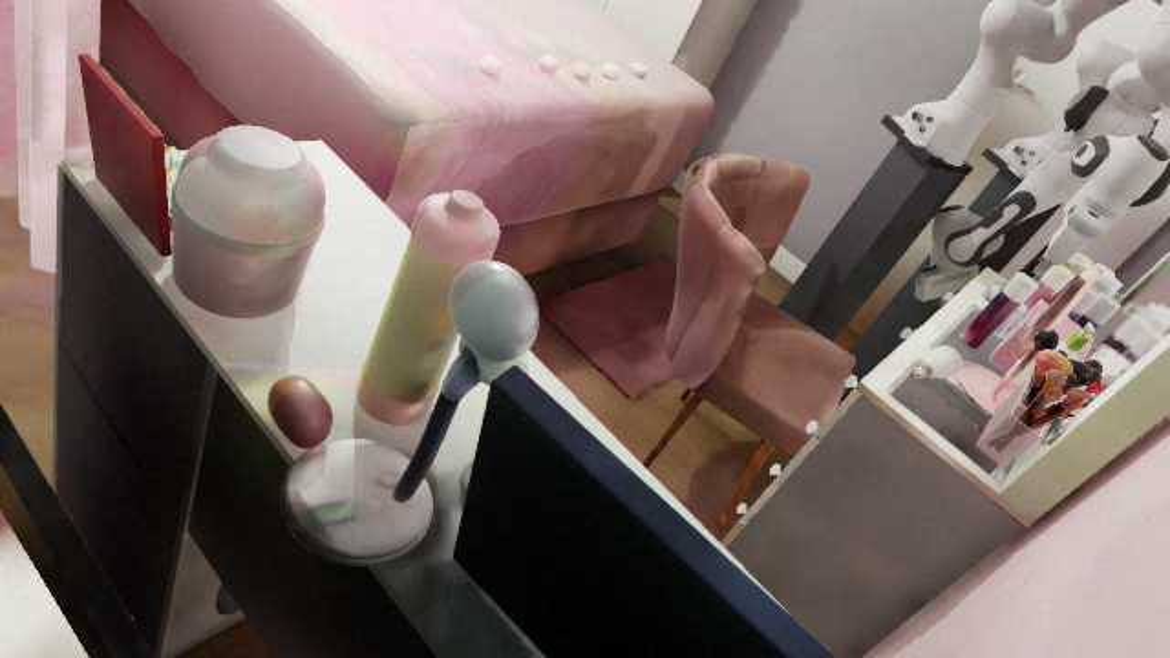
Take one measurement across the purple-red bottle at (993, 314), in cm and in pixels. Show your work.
True size ≈ 13.2 cm
Edges: (965, 343), (1010, 298)
Size in the image = sqrt((1010 - 965)^2 + (343 - 298)^2) = 64 px
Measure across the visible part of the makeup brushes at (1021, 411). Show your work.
True size ≈ 21.9 cm
Edges: (983, 452), (1073, 358)
Size in the image = sqrt((1073 - 983)^2 + (452 - 358)^2) = 130 px
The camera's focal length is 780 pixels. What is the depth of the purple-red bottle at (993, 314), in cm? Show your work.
Depth = focal length * true size / size in the image = 780 * 13.2 / 64 = 160.9 cm
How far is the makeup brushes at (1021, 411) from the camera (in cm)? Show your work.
Depth = focal length * true size / size in the image = 780 * 21.9 / 130 = 131.4 cm
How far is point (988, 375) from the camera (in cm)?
161.7
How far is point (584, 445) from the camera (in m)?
0.535
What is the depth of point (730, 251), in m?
1.629
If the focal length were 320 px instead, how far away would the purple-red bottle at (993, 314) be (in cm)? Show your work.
Depth = focal length * true size / size in the image = 320 * 13.2 / 64 = 66.0 cm
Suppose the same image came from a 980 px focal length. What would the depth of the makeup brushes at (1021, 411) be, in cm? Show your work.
Depth = focal length * true size / size in the image = 980 * 21.9 / 130 = 165.1 cm
